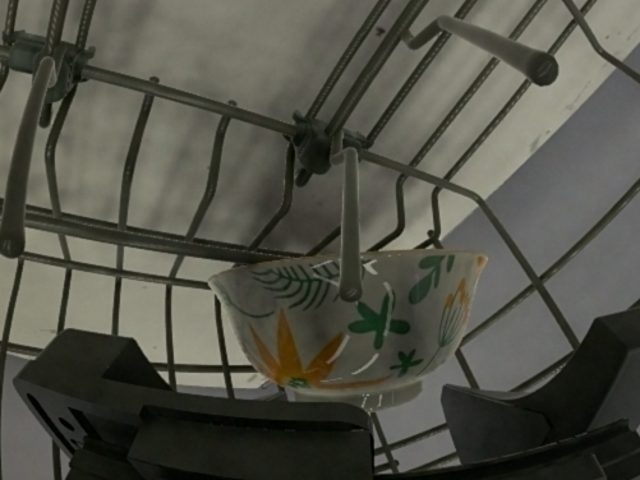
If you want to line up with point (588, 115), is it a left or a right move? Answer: right
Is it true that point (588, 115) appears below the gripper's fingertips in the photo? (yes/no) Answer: no
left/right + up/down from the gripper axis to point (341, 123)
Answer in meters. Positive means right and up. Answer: [-0.007, 0.117]
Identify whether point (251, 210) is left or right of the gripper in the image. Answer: left
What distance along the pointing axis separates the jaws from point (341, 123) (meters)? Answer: 0.017
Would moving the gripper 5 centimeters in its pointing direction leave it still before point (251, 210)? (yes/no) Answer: yes
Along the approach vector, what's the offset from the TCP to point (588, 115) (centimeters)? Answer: 13.5
